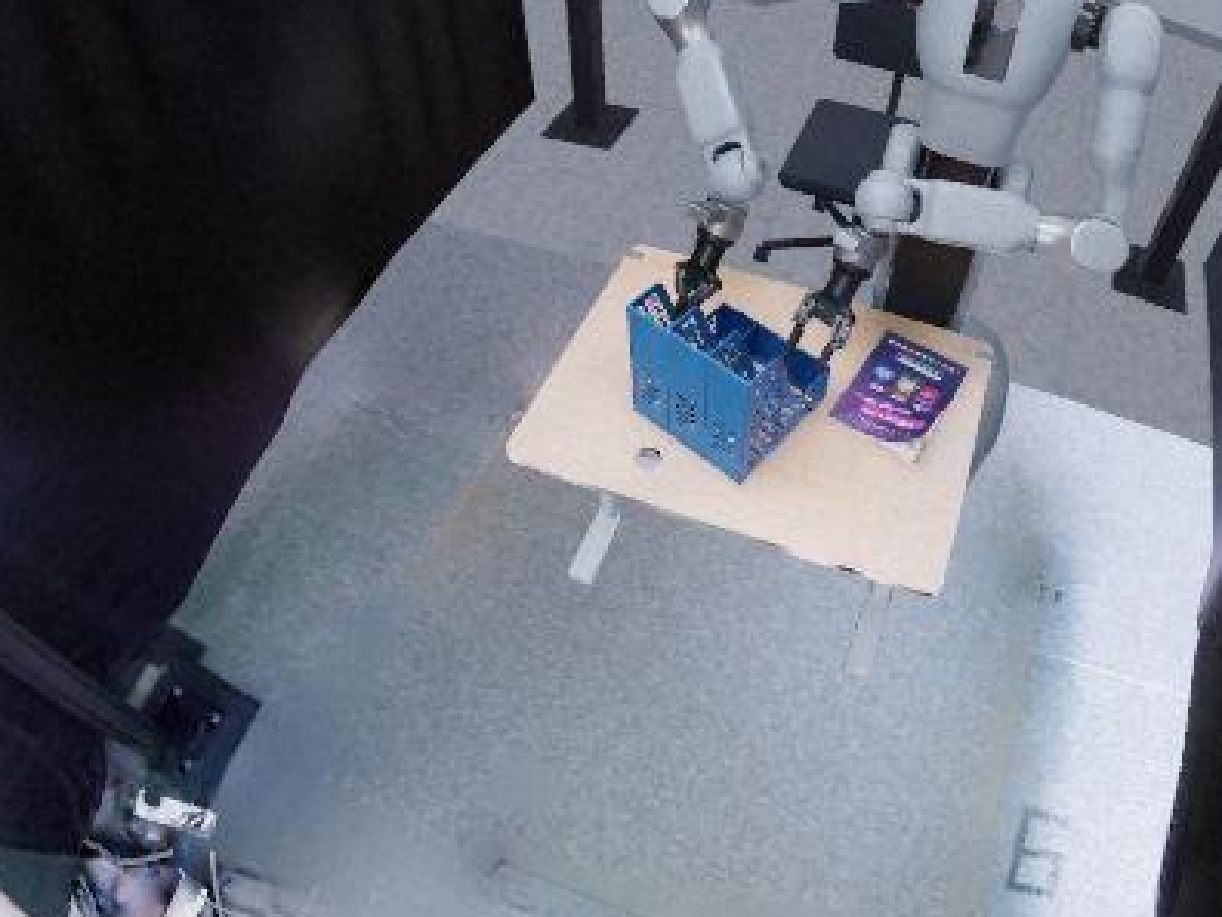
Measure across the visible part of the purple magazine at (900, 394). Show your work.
Real size ≈ 18.3 cm
Opposite edges: (858, 370), (940, 417)
Size in the image = √((940 - 858)² + (417 - 370)²) = 95 px
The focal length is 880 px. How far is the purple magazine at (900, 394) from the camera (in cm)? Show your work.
Depth = focal length × real size / size in the image = 880 × 18.3 / 95 = 169.5 cm
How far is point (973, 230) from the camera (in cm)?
131.0
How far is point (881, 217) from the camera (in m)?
1.324
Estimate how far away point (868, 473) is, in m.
1.542
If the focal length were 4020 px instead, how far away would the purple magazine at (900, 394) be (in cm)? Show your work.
Depth = focal length × real size / size in the image = 4020 × 18.3 / 95 = 774.4 cm
